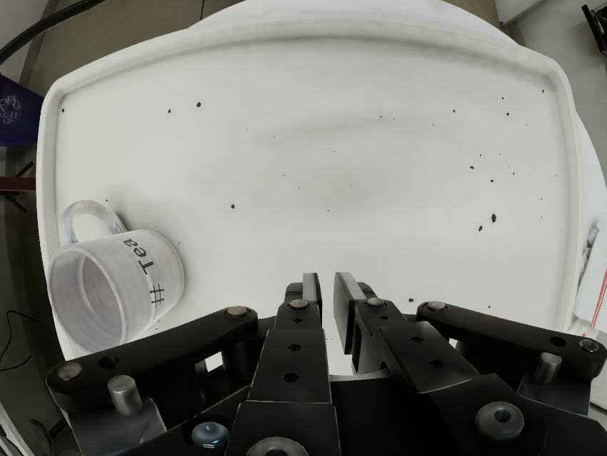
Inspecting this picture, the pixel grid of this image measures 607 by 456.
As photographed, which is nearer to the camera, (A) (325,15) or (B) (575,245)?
(A) (325,15)

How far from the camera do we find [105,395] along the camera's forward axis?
3.4 centimetres

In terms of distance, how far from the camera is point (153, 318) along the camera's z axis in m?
0.17

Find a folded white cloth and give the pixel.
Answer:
(598, 280)

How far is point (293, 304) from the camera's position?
7.5cm

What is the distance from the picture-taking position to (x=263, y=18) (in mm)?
176

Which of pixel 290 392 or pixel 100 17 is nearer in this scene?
pixel 290 392

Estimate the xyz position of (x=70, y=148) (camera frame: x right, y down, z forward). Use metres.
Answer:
(-0.262, -0.088, 0.208)

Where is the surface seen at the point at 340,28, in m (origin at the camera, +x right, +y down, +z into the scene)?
(0.033, -0.175, 0.187)

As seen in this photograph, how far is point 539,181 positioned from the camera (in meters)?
0.22

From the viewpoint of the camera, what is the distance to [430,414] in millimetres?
27

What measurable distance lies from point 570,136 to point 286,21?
349 mm

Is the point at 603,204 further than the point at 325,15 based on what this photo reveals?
Yes

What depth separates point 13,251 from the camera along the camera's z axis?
2.941 feet

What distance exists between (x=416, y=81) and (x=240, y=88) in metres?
0.16

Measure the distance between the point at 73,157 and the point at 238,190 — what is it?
0.21 metres

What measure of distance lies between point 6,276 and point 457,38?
2.06 meters

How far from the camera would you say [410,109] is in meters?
0.21
